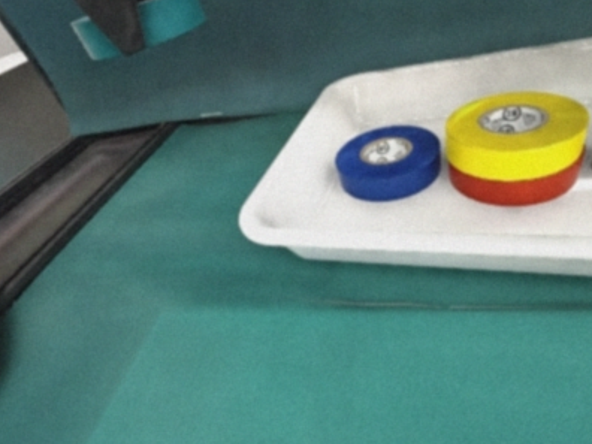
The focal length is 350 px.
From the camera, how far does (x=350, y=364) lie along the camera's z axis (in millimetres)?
148

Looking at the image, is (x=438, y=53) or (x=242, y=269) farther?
(x=438, y=53)

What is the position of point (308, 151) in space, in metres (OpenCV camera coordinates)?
(0.011, -0.052, 0.269)

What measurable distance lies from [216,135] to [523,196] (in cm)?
33.8

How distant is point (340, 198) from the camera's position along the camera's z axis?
26.3cm

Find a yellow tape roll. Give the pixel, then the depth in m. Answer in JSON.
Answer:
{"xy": [498, 139], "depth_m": 0.195}

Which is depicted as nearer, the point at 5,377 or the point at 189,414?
the point at 189,414

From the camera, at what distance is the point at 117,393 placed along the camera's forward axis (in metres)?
0.172

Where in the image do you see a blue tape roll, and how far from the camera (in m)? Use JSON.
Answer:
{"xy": [416, 168], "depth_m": 0.230}

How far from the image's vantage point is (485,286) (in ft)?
0.568

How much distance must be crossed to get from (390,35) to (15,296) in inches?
15.78

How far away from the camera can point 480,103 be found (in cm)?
23.2

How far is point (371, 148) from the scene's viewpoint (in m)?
0.272

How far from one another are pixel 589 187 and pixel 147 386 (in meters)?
0.263

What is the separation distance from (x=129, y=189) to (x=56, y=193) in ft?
0.480

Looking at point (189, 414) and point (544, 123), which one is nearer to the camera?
point (189, 414)

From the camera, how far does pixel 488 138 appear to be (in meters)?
0.199

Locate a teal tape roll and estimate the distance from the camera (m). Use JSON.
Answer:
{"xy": [175, 6], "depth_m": 0.202}

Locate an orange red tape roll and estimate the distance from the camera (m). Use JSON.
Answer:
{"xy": [565, 177], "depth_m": 0.191}

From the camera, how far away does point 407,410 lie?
127mm

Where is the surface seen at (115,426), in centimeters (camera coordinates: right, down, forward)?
(-7.9, 9.1, 15.8)
